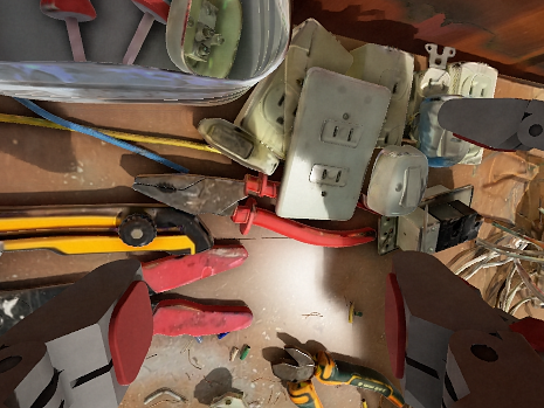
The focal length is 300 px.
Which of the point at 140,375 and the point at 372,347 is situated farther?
the point at 372,347

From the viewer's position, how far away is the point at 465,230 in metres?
0.27

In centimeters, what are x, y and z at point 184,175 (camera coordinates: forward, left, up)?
(21.4, 6.0, 2.0)

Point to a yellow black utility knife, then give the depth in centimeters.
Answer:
(146, 221), 21.0 centimeters

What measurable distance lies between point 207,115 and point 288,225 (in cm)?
10.5

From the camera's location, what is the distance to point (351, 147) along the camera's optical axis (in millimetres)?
224

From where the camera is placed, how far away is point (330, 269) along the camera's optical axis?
0.940 feet

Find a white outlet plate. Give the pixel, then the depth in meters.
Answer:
[305,188], 0.231 meters

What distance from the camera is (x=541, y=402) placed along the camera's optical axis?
6.0 centimetres

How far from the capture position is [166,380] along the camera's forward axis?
0.27 meters

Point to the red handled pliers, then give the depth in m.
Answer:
(170, 188), 0.214 m

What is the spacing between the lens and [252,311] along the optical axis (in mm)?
276

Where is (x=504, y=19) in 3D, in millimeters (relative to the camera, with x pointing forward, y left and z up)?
(247, -214, 170)

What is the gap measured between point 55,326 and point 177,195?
123 millimetres

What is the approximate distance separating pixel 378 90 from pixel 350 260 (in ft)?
0.52

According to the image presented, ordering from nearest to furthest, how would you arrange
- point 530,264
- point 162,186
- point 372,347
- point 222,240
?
1. point 162,186
2. point 222,240
3. point 372,347
4. point 530,264

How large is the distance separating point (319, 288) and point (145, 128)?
203 mm

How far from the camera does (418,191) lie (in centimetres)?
23.7

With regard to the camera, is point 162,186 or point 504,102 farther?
point 162,186

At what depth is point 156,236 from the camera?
22.1cm
